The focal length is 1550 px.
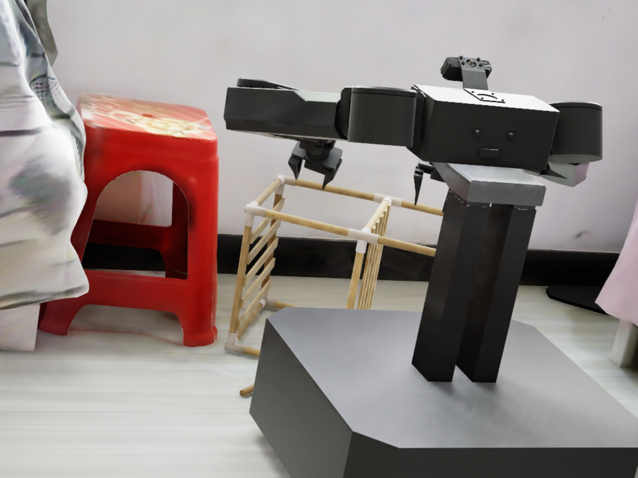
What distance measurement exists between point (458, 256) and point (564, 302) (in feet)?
4.900

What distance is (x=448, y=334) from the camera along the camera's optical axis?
2874 millimetres

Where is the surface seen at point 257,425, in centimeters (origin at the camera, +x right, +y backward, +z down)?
(-12.2, -307.0, 37.0)

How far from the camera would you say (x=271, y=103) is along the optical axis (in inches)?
117.87

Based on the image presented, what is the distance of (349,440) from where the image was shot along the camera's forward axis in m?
2.646

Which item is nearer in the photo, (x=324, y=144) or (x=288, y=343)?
(x=288, y=343)

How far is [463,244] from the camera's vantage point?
2.814 metres

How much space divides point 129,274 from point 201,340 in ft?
0.740

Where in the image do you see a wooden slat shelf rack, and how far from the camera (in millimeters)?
(375,250), 3547 millimeters

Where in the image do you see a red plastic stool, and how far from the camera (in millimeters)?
(177,136), 3396 millimeters

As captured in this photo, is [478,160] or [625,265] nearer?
[478,160]

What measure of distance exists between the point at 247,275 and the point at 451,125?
0.816 meters

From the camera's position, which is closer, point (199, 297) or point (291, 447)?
point (291, 447)

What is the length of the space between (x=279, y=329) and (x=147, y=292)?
539 millimetres

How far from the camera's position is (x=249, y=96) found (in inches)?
119.77

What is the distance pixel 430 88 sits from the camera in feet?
9.463

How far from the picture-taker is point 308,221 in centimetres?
339.0

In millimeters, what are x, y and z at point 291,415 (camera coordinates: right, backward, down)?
(-52, -2903, 331)

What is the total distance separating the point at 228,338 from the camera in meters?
3.499
